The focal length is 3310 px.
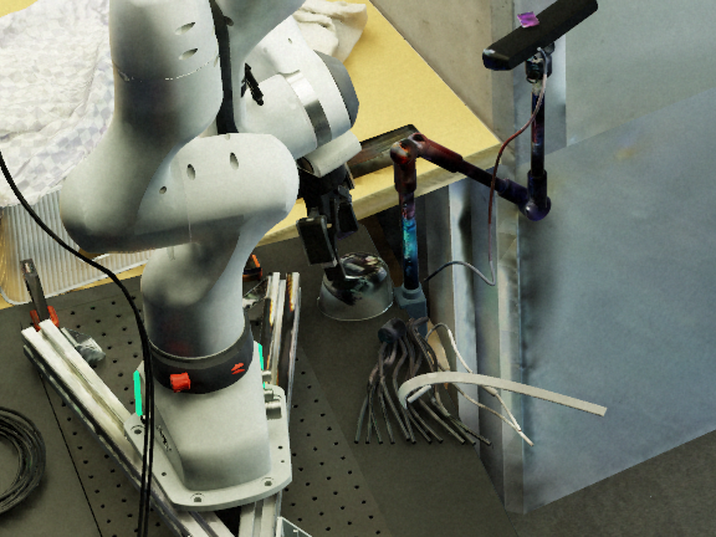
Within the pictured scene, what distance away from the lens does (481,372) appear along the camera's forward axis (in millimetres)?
4777

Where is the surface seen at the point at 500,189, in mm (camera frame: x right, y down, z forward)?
(170, -94, 3955)

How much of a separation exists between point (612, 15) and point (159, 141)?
1.075 metres

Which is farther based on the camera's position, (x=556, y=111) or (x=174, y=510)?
(x=556, y=111)

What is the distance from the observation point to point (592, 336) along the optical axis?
472.7 centimetres

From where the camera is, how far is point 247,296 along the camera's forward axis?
4.009m

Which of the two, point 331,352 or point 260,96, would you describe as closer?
point 260,96

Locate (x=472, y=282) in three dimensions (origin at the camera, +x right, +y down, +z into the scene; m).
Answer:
(0.158, 0.020, 4.546)

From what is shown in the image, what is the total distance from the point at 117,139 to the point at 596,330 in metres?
1.394

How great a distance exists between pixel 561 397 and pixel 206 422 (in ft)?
1.395

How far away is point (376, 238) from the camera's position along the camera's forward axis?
475.3cm

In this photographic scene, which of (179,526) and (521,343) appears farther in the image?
(521,343)

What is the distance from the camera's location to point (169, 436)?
3680mm

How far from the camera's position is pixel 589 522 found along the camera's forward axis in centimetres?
487.2

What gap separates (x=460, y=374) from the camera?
3.827 metres

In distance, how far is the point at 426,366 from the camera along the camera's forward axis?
3.929m

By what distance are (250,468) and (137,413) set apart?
0.173 meters
